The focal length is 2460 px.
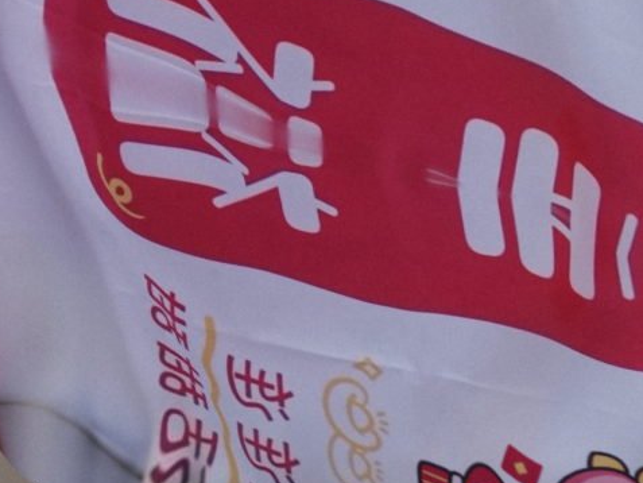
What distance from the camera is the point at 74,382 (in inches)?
94.29

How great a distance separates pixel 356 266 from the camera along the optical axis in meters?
2.033

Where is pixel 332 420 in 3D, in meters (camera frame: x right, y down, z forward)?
(0.010, 0.157, 2.170)

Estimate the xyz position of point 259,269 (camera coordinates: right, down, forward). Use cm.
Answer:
(-5.3, 2.4, 210.3)

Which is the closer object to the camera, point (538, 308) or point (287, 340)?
point (538, 308)

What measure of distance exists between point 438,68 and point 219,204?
0.297m

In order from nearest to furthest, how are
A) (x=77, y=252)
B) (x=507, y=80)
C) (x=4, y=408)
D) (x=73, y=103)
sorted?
(x=507, y=80), (x=73, y=103), (x=77, y=252), (x=4, y=408)

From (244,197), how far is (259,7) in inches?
7.79

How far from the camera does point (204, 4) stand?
1967mm

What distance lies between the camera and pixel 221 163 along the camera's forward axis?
6.750ft

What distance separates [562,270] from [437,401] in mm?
227

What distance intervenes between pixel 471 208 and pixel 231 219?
24.7 cm

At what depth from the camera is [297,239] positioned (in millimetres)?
2047

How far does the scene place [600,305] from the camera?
1.890 m

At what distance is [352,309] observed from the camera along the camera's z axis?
6.792 feet

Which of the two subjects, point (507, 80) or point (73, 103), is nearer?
point (507, 80)

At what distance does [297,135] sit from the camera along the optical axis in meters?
1.979

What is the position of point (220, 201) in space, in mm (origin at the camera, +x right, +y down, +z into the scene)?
(-86, -34, 2086)

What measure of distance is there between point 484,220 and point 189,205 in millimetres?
296

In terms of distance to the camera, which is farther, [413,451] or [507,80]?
[413,451]

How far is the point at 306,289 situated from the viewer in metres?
2.083

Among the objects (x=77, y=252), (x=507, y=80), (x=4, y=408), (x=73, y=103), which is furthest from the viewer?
(x=4, y=408)

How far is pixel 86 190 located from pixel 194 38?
0.837 ft
